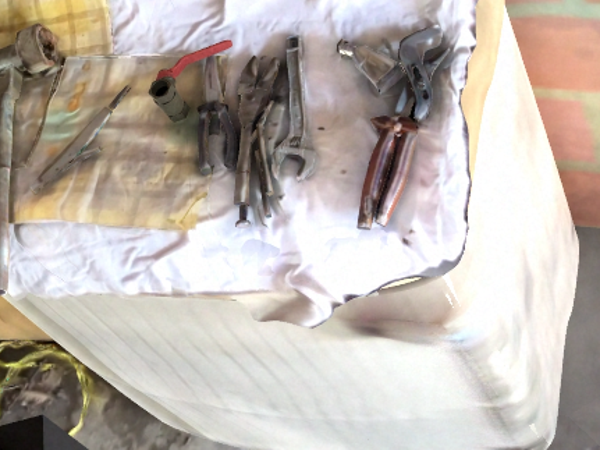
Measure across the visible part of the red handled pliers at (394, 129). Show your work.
Physical span ~ 24.4 cm
Edges: (361, 229), (430, 26)
Apparent span = sqrt((430 - 361)**2 + (229 - 26)**2) = 214 px
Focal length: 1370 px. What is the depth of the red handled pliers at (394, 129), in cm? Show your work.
Distance from the camera = focal length * physical span / apparent span = 1370 * 24.4 / 214 = 156.2 cm
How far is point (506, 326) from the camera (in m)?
1.69
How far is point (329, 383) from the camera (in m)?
1.77
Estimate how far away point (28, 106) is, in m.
1.66
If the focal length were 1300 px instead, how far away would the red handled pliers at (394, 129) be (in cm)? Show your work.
Distance from the camera = focal length * physical span / apparent span = 1300 * 24.4 / 214 = 148.2 cm
